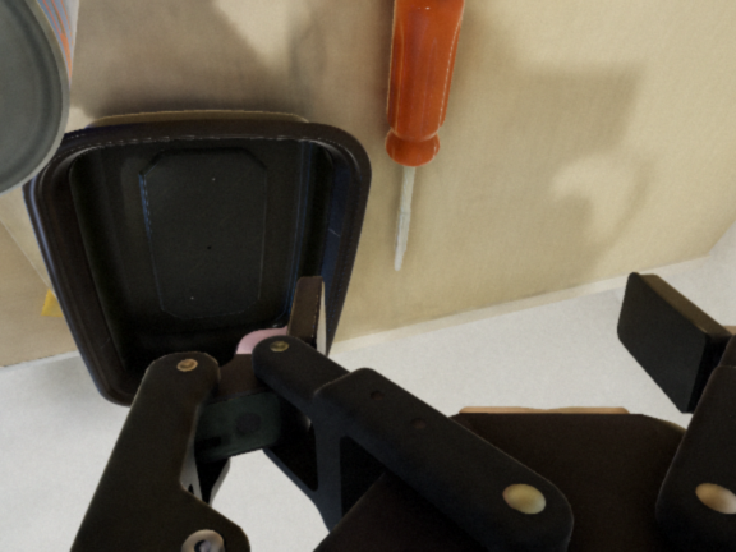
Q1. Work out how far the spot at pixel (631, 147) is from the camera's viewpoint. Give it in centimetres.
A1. 36.5 cm

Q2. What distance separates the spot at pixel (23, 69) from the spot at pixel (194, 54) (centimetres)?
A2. 13.3 cm

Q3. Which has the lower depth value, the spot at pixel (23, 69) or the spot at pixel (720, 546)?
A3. the spot at pixel (720, 546)

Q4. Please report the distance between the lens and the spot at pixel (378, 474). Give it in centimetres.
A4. 10.1 cm

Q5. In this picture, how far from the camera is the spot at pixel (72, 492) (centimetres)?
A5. 45.0 cm

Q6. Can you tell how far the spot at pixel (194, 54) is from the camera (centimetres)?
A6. 22.9 cm

